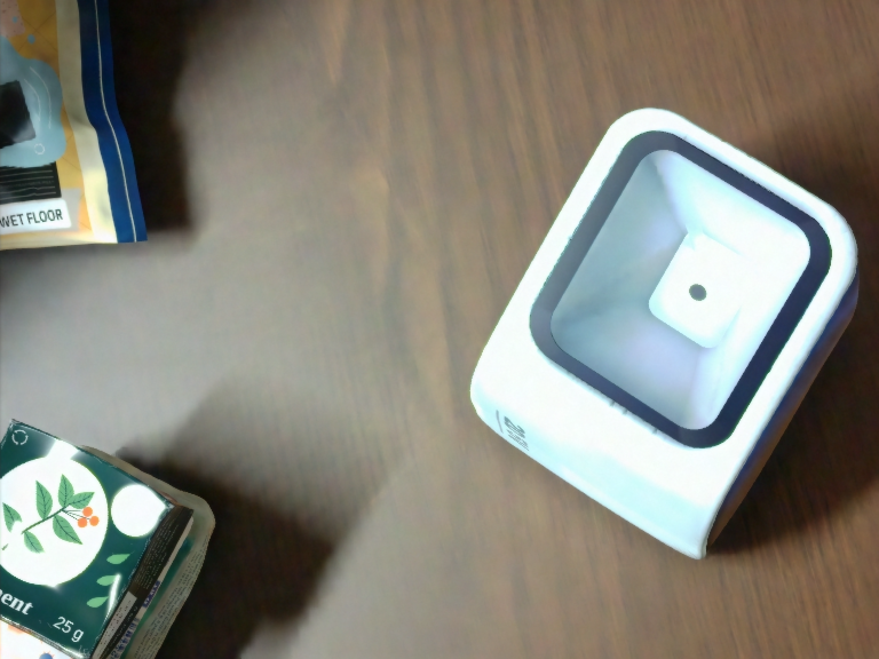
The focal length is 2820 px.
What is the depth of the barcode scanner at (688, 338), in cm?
86.6
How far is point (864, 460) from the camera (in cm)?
91.0
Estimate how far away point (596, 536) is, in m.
0.92
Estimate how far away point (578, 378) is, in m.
0.87
